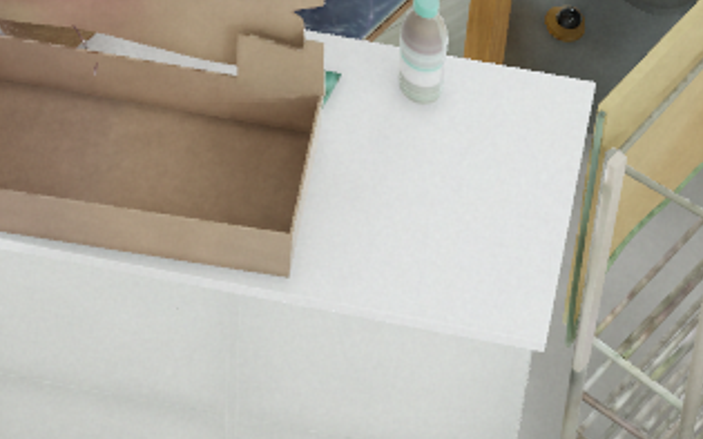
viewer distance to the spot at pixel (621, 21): 5.70 m.
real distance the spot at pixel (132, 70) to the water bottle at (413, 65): 0.37 m.
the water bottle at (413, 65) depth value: 4.45 m.
